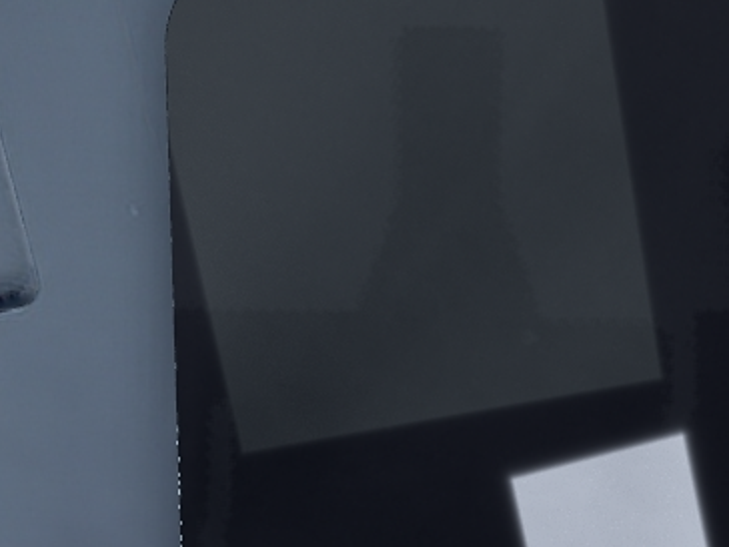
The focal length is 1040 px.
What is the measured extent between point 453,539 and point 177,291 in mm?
45

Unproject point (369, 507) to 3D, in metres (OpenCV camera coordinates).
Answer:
(0.001, 0.029, 0.127)

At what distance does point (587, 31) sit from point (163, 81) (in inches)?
2.03

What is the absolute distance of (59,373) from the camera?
0.137m

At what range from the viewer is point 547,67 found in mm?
116

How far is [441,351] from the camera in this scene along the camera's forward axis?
0.122m

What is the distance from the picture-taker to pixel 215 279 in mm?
123

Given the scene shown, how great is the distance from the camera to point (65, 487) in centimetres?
13.9

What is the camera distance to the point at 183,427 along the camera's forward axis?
12.7 centimetres

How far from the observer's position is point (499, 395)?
0.123 m

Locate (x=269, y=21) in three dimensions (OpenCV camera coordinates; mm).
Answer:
(-10, -28, 118)

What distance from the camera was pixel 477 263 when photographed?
0.395 feet

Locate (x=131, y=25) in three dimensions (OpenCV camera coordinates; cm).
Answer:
(-2.8, -3.0, 12.8)

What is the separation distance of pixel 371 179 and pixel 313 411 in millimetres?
29

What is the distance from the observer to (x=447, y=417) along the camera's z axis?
0.124 meters
